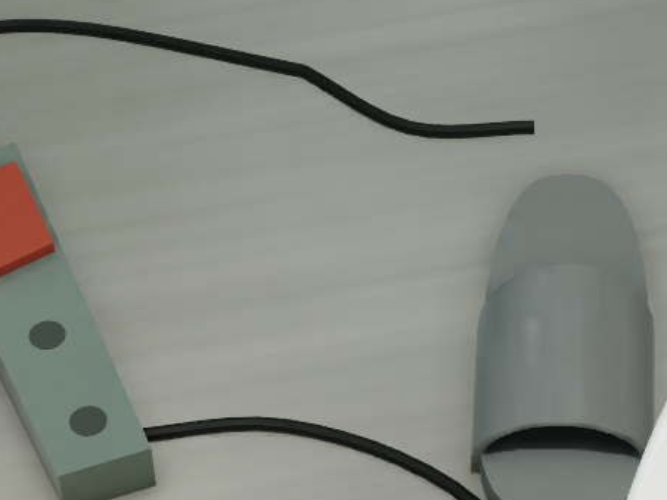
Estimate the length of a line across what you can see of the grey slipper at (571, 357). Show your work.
Physical size: about 10.4 cm
Edge pixels: (476, 353), (655, 362)
Apparent size = sqrt((655 - 476)^2 + (362 - 353)^2) = 179 px
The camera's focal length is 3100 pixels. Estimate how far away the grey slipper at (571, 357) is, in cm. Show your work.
Distance from the camera = focal length * physical size / apparent size = 3100 * 10.4 / 179 = 180.1 cm
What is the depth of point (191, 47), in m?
2.029
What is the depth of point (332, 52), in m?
2.035
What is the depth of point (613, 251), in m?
1.888
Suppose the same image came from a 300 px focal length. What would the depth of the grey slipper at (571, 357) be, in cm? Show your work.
Distance from the camera = focal length * physical size / apparent size = 300 * 10.4 / 179 = 17.4 cm
